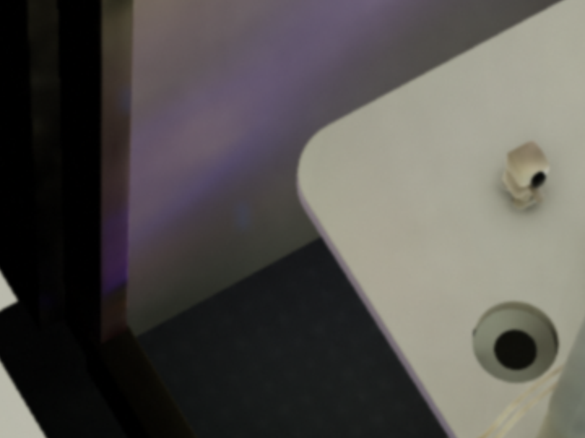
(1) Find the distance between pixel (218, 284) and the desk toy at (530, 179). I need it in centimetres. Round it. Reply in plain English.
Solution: Around 102 cm.
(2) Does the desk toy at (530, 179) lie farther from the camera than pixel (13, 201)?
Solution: No
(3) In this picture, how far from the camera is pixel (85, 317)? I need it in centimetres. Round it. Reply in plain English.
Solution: Around 368 cm.
